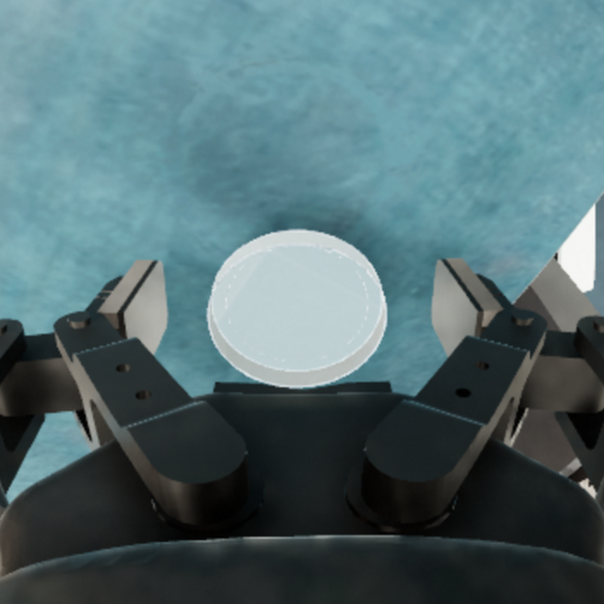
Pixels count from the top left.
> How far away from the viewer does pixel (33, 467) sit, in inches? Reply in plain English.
The range from the camera to pixel (33, 467) is 9.6 inches.
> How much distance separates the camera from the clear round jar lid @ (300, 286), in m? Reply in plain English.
The camera is separated from the clear round jar lid @ (300, 286) by 0.179 meters.
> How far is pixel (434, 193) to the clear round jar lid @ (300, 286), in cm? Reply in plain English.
As the crow flies, pixel (434, 193) to the clear round jar lid @ (300, 286) is 5.4 centimeters.
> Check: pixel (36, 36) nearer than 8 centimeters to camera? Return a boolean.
false
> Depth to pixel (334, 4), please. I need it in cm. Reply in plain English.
From the lens, pixel (334, 4) is about 12.9 centimeters away.
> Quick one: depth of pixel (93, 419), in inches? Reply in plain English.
The range from the camera to pixel (93, 419) is 3.5 inches.
